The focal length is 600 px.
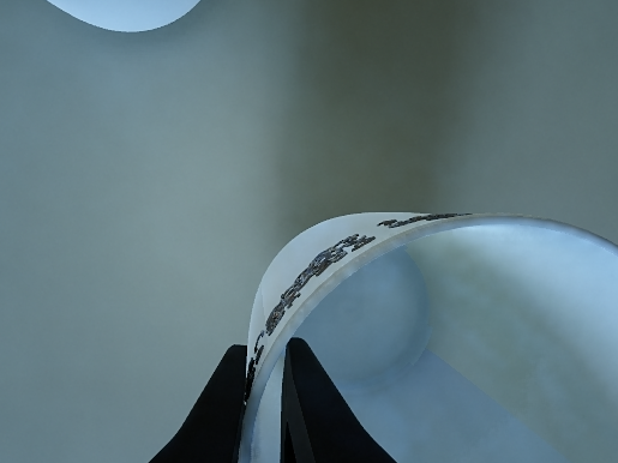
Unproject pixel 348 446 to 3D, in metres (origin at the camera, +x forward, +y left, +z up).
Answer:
(0.072, -0.005, -0.026)

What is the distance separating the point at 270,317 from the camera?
0.115 metres

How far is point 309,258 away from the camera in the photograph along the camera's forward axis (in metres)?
0.125

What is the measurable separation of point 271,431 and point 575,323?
73 mm

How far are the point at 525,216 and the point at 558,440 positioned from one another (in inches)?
2.76

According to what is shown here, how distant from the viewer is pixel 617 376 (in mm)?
126

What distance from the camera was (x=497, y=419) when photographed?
0.161 meters

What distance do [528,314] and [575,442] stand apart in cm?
3.0

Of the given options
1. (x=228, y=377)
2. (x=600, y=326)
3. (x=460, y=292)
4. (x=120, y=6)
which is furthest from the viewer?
(x=460, y=292)

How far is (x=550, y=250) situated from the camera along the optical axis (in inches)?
4.50

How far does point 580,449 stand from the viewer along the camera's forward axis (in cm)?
13.4

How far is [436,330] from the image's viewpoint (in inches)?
7.86

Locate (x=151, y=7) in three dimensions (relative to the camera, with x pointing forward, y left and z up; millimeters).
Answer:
(160, 43, 62)

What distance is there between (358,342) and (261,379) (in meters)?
0.112

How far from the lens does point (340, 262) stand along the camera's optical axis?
10.0 centimetres

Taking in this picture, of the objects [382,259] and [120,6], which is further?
[382,259]

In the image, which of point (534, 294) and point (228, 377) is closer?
point (228, 377)

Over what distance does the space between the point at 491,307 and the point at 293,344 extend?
0.280 ft

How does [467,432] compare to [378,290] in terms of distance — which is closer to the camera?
[467,432]

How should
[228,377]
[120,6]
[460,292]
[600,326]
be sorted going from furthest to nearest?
[460,292] → [120,6] → [600,326] → [228,377]

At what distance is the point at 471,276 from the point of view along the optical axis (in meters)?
0.174

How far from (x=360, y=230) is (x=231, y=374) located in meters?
0.041

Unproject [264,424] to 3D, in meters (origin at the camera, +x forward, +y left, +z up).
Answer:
(0.140, 0.011, -0.045)
